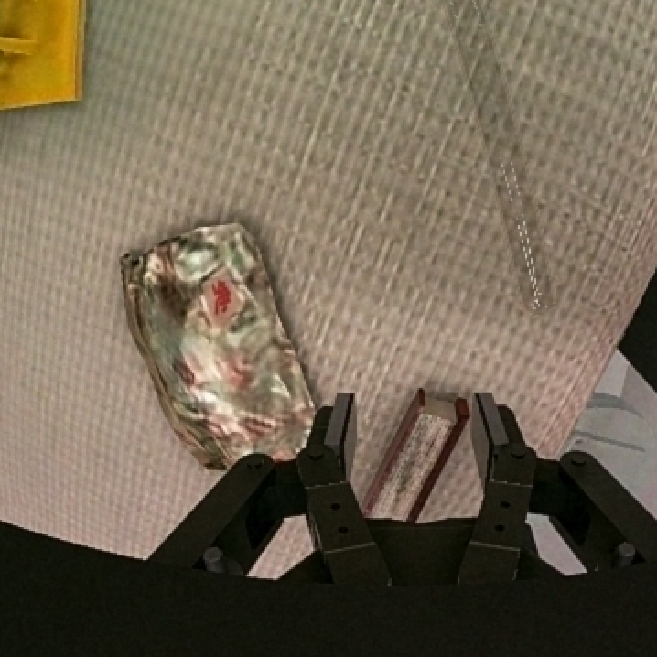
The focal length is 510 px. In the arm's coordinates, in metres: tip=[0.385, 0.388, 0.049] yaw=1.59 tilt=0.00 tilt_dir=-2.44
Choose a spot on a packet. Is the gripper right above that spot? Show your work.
Packet: pixel (231, 330)
Spot straight below the gripper: (411, 327)
Gap right in the picture ≈ -0.095 m
Gap up in the picture ≈ 0.005 m
Picture right, in the arm's axes = (cos(yaw), sin(yaw)) = (cos(1.59), sin(1.59)) = (-0.019, 1.000)
Picture up, in the arm's axes = (-sin(yaw), cos(yaw)) = (-1.000, -0.019)
Move = gap right × picture right + gap up × picture up = -0.095 × (-0.019, 1.000) + 0.005 × (-1.000, -0.019) = (-0.003, -0.095) m
Goal = tip + move = (0.385, 0.388) + (-0.003, -0.095) = (0.382, 0.293) m
Length of the move = √((-0.003)² + (-0.095)²) = 0.095 m
Lined up (within 0.02 m)? 0.095 ≥ 0.02, so no
